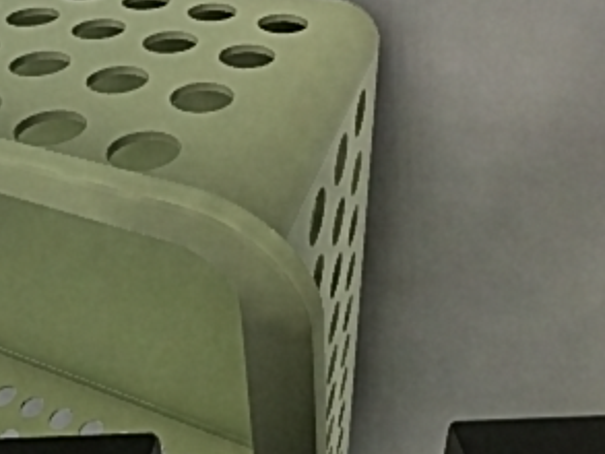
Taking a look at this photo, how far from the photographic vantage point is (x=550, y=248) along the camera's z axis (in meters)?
0.157

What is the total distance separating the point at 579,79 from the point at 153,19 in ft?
0.279

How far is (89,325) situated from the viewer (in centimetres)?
25.4

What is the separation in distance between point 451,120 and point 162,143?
79mm

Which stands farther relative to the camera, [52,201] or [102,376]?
[102,376]

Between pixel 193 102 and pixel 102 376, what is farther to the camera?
pixel 102 376

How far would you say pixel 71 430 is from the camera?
0.889 ft

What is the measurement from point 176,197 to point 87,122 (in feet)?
0.095

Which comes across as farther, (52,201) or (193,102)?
(193,102)

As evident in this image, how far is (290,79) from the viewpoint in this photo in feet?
0.324

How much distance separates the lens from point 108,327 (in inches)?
9.84

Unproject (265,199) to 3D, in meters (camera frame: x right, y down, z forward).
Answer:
(-0.005, -0.004, 0.079)

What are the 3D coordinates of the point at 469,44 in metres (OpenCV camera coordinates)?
(0.035, -0.039, 0.130)

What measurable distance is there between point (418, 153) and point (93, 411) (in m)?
0.194

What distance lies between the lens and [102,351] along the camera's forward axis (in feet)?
0.868

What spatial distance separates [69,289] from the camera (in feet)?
0.799

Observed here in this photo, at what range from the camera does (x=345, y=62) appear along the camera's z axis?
11.1 cm
